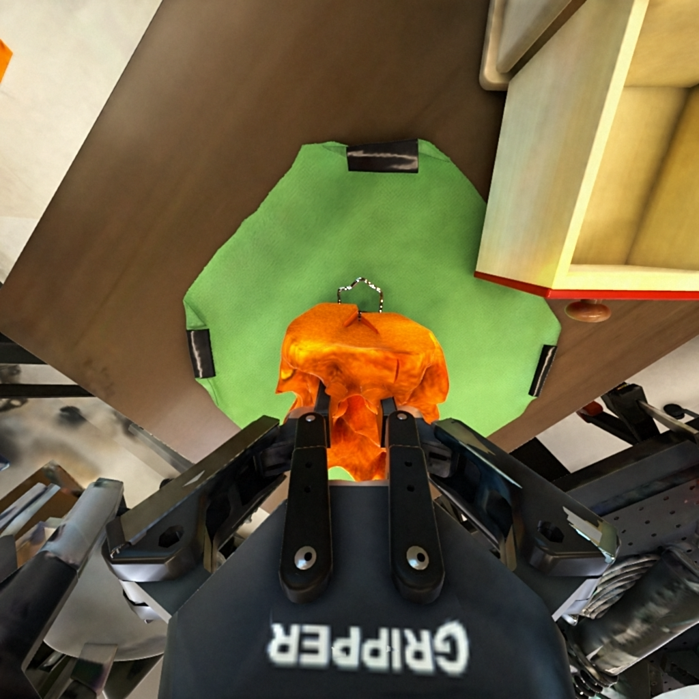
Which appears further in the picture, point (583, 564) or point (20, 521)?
point (20, 521)

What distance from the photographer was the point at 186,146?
0.189m

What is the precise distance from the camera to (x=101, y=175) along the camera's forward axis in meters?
0.196

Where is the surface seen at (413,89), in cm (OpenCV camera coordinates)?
(4.2, -17.3, 17.6)

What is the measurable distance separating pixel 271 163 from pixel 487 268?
173 millimetres

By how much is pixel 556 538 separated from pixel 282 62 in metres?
0.275

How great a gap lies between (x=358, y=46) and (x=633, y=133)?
0.607 ft

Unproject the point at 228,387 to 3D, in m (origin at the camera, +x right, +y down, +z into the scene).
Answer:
(-0.117, 0.037, 0.257)

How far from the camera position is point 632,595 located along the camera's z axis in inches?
11.84

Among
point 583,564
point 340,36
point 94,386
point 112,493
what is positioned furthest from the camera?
point 112,493

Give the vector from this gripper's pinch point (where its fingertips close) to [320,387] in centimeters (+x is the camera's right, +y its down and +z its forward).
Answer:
(-1.9, -0.5, -1.7)

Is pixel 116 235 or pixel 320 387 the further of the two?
pixel 116 235

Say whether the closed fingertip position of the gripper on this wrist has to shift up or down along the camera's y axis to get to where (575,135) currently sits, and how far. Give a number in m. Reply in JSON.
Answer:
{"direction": "up", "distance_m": 0.118}

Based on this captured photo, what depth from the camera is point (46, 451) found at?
3.924 feet

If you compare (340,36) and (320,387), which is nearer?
(320,387)

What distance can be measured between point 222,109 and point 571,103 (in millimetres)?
203

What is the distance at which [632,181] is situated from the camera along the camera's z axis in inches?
7.12

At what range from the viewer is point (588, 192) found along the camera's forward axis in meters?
0.113

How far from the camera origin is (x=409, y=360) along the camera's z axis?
129 millimetres

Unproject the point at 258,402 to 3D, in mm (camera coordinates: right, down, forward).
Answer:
(-90, 52, 263)

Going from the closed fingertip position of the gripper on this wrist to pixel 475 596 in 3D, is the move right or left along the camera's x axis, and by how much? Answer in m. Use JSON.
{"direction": "right", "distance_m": 0.025}

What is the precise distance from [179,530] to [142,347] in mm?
232

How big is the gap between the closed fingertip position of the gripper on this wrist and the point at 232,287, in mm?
142

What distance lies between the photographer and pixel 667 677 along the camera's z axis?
40.6 cm

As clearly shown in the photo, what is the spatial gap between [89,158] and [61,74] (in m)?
0.987

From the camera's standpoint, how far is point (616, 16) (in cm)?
9.8

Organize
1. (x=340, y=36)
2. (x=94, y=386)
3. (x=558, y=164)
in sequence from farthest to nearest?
(x=94, y=386) > (x=340, y=36) > (x=558, y=164)
